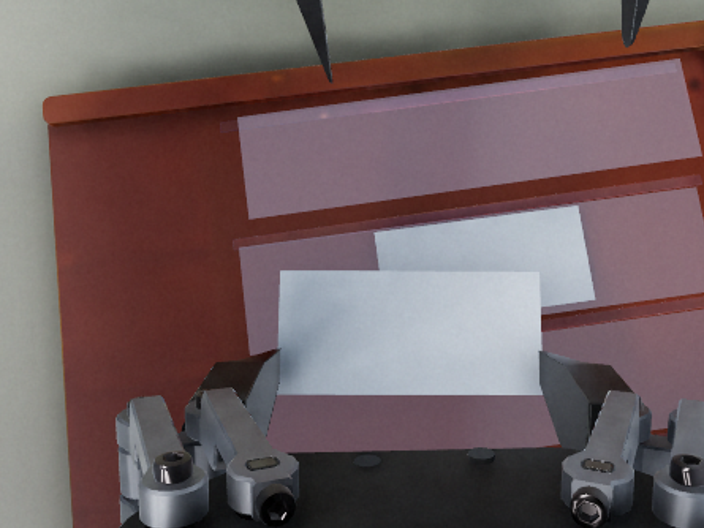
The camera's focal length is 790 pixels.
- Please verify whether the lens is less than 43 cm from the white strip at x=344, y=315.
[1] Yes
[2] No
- 1
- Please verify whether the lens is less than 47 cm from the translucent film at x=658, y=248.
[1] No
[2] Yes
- 2
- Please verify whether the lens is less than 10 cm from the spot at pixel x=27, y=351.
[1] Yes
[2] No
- 2
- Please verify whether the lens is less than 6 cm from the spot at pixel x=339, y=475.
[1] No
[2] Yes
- 1
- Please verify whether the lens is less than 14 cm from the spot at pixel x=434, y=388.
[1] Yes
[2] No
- 2
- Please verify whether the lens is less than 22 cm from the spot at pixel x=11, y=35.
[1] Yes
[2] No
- 2
